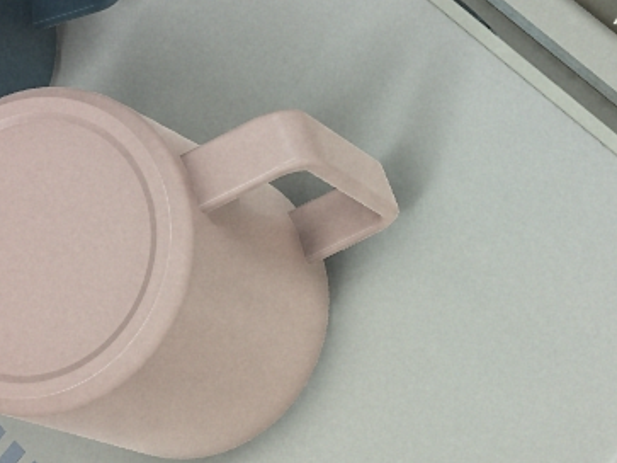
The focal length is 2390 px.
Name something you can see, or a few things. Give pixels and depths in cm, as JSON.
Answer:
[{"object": "pink mug", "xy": [22, 208], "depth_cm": 56.3}]

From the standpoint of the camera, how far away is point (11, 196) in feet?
1.854

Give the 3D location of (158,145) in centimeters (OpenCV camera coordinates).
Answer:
(-3.5, -2.0, 55.6)

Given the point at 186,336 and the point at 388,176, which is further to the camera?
the point at 388,176

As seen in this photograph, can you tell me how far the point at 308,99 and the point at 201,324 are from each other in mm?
106

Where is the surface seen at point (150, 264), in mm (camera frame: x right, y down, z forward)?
(-36, 8, 548)

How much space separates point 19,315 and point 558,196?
0.147m

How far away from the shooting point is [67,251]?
0.557 meters

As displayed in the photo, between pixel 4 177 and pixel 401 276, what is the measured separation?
0.117 m

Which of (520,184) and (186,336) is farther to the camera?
(520,184)

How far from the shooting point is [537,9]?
24.75 inches

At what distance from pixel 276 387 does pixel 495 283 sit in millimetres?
63

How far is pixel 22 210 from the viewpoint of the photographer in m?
0.563

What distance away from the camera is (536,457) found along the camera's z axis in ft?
1.986

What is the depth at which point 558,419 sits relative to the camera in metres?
0.605

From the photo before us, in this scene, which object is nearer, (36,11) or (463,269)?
(463,269)

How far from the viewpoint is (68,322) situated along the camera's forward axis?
553 millimetres

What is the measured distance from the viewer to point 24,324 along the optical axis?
0.557 metres
